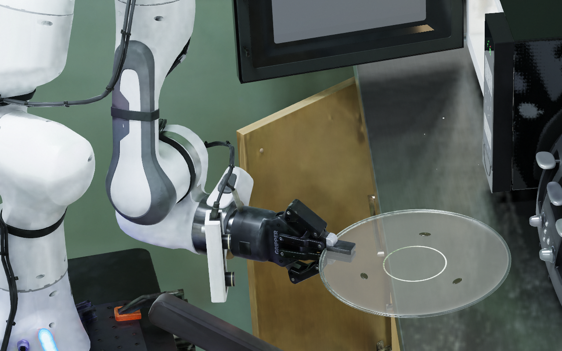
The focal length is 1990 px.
Estimate, in the real 3D scene, the distance from the glass turntable at <430, 281> to point <324, 186>. Use a full sentence.
A straight line from the glass turntable at <430, 281> to point <324, 186> would be 0.80m long.

Give me the depth of the glass turntable at <430, 281>. Use a full sentence.
Measured from the camera, the glass turntable at <430, 281> is 2.69m away.

What is the Euclidean distance between point <98, 147> and point <45, 142>? Use a full sentence.
Between point <98, 147> and point <45, 142>, the distance is 0.99m.

